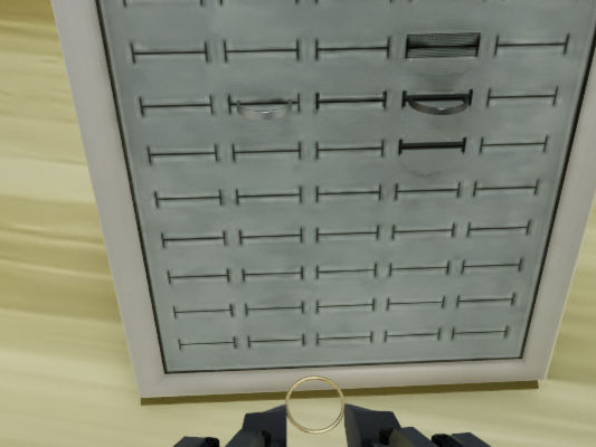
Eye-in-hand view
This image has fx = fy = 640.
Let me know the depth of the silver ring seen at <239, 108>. 22.0 cm
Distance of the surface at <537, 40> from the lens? 21.7 cm
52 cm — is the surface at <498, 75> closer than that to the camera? Yes
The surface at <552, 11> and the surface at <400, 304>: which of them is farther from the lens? The surface at <400, 304>
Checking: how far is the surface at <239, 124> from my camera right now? 23.0 cm
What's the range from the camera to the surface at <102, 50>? 21.2 cm
